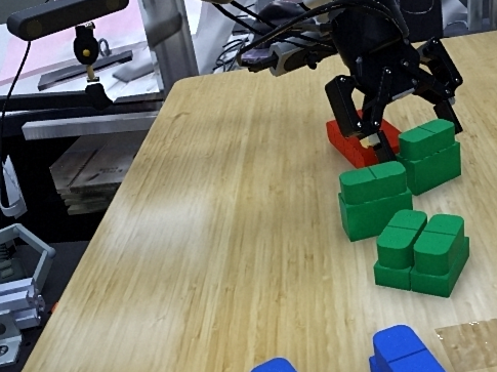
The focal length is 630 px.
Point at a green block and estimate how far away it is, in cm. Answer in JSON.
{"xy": [437, 256], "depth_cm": 48.8}
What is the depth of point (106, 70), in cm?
154.3
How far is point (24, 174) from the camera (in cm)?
159.5
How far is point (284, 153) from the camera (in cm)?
79.2
